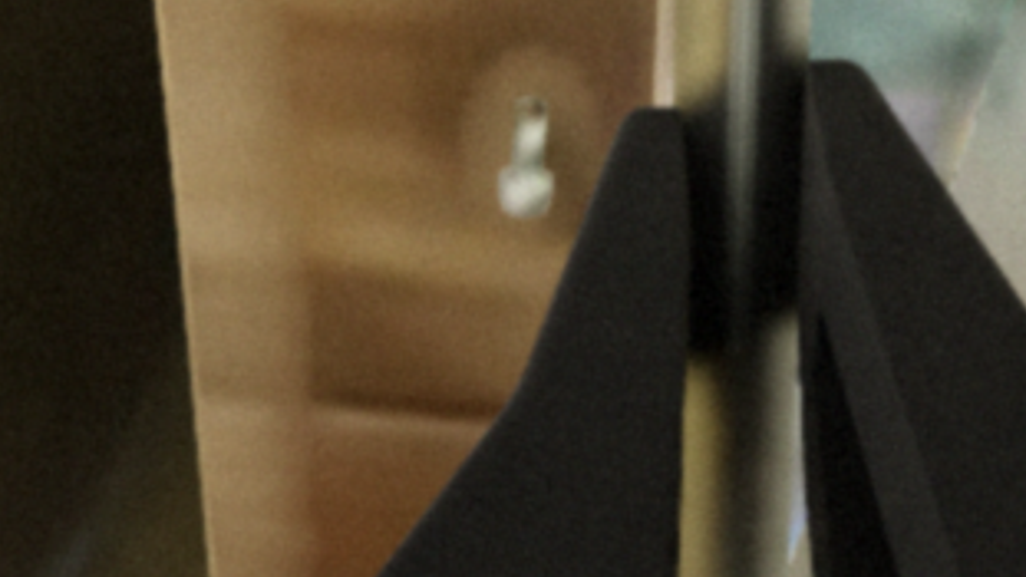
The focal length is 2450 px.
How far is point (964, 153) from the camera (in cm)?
18.5
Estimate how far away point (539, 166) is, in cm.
22.6
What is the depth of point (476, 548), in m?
0.101
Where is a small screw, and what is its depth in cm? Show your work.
Position in the image: (532, 179)
Endpoints: (526, 96), (526, 216)
Span in the image = 216 - 96 = 120 px
True span ≈ 1.2 cm
Depth = focal length * true span / span in the image = 2450 * 1.2 / 120 = 24.5 cm
